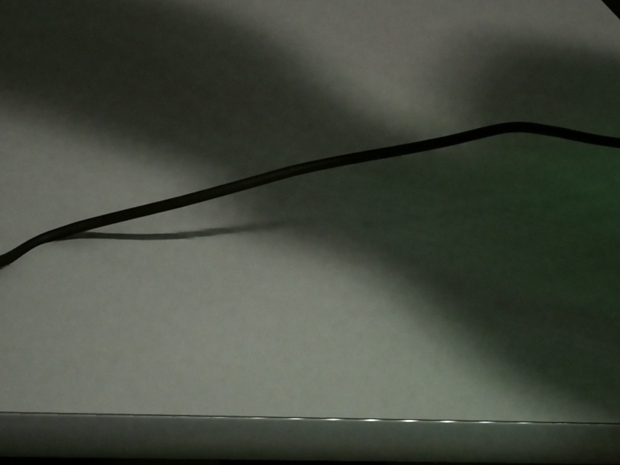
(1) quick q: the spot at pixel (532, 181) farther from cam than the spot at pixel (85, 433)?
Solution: Yes
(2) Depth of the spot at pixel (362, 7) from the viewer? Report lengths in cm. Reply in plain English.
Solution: 85.5 centimeters from the camera.
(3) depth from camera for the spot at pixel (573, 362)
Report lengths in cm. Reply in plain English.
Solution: Maybe 58.5 centimeters.
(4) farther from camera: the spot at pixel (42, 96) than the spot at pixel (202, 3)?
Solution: No
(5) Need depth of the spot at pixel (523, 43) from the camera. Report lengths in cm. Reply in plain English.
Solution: It's roughly 84.6 centimeters from the lens.
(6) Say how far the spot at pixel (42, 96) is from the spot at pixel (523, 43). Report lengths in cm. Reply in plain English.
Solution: Approximately 24.5 centimeters.
